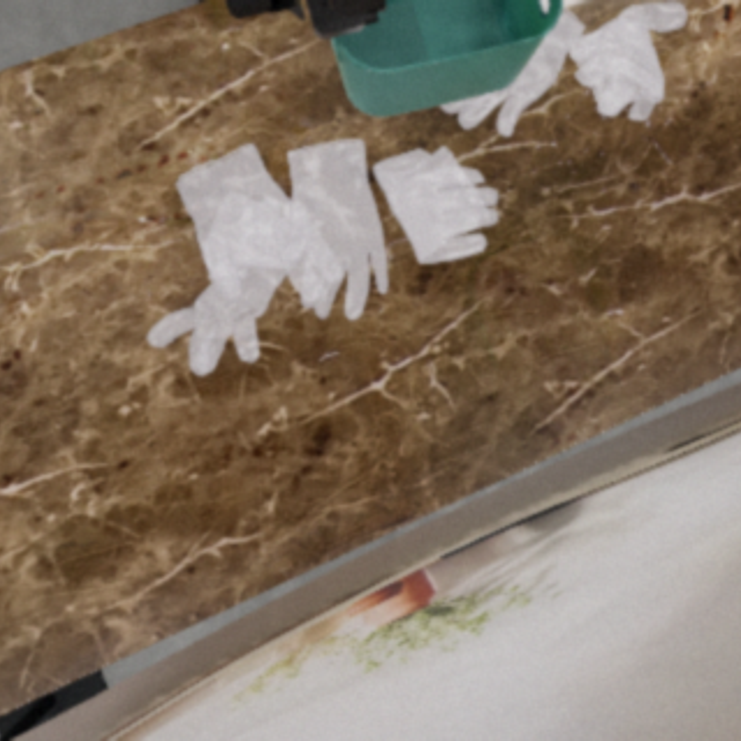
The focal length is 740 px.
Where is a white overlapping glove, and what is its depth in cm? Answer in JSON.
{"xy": [239, 216], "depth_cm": 91.3}
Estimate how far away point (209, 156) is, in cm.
92.4
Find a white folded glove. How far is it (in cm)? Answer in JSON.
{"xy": [610, 63], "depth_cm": 99.7}
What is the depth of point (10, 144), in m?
0.892
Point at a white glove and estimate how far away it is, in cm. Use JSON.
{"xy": [346, 214], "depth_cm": 94.1}
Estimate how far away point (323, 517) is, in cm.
91.5
